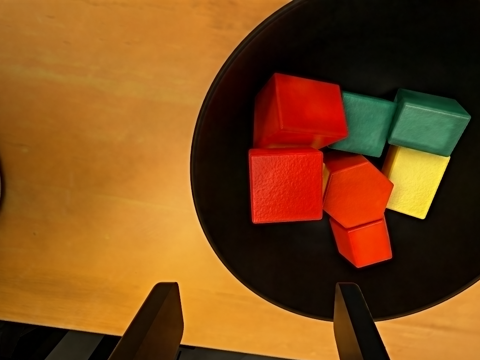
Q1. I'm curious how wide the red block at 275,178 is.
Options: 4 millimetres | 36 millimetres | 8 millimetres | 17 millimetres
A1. 36 millimetres

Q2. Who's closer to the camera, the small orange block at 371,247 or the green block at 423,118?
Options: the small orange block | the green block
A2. the green block

